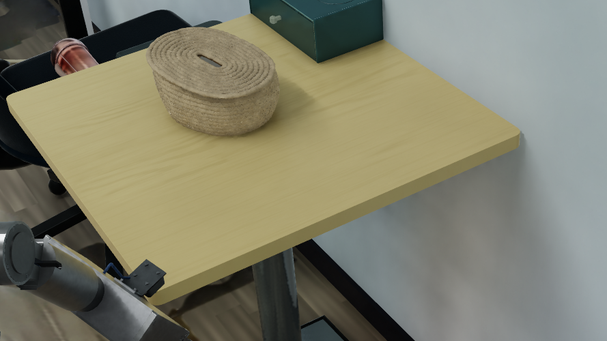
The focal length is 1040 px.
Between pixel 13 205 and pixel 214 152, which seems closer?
pixel 214 152

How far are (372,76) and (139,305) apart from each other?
899mm

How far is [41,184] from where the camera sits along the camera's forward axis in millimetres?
2871

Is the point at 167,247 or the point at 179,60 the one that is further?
the point at 179,60

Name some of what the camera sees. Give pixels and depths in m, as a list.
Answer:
- beige woven basket lid (173, 56): 1.650 m

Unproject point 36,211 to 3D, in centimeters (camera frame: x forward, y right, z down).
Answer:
(277.2, -71.4, 10.9)

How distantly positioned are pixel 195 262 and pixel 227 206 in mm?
123

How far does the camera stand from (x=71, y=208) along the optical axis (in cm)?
255.0

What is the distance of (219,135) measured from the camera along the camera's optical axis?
5.327ft

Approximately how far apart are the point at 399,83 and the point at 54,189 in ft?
4.498

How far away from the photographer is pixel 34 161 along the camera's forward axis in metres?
2.232

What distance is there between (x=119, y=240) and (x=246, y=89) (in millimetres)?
309

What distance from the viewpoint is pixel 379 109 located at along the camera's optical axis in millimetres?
1656

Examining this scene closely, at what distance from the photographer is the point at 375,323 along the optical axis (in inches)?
90.62

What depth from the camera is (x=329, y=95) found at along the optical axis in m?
1.703

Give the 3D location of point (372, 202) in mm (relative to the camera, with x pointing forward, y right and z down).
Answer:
(1472, 98, 46)

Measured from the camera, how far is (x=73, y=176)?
5.145 ft

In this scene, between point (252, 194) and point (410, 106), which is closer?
point (252, 194)
